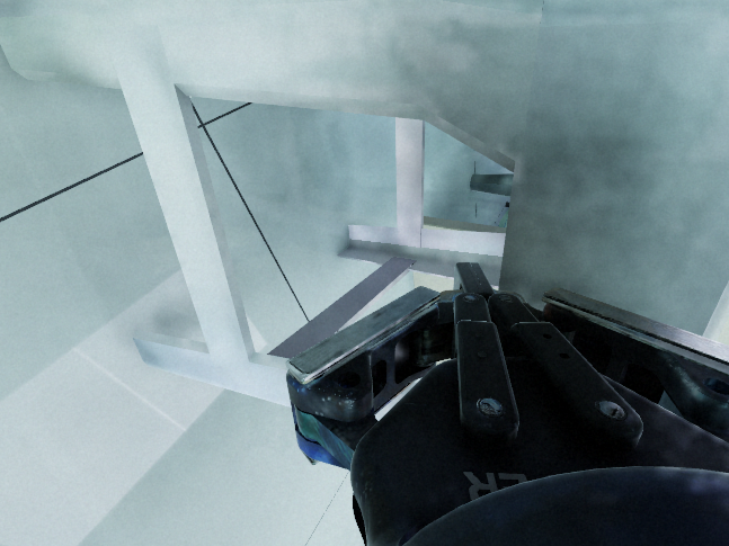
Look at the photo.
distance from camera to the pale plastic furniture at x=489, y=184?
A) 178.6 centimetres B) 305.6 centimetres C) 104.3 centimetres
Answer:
C
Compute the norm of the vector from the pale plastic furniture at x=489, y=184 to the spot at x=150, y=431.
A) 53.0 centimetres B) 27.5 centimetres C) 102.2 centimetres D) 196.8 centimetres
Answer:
C
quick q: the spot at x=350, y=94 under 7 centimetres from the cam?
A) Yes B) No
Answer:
B
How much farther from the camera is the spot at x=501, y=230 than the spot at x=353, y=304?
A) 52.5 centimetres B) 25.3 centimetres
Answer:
B
